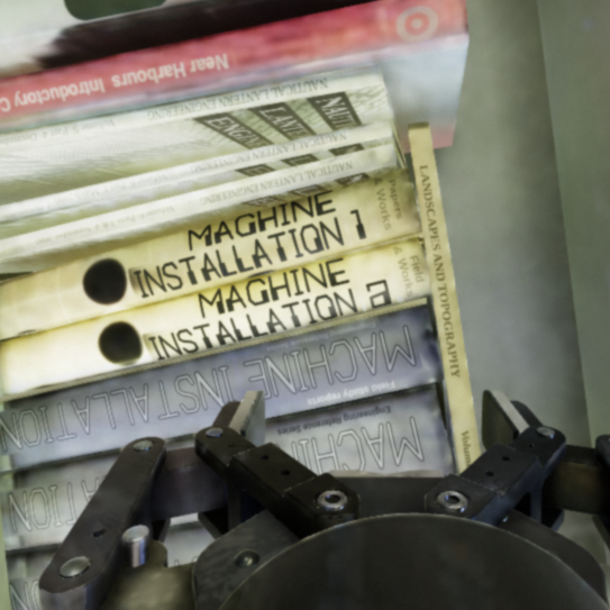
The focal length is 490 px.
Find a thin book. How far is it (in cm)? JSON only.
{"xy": [426, 203], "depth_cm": 18.4}
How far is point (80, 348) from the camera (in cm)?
24.3
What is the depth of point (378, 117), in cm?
21.3
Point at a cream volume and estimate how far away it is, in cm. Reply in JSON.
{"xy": [222, 311], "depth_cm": 23.0}
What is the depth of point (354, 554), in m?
0.066
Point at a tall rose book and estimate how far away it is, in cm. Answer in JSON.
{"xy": [424, 30], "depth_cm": 16.0}
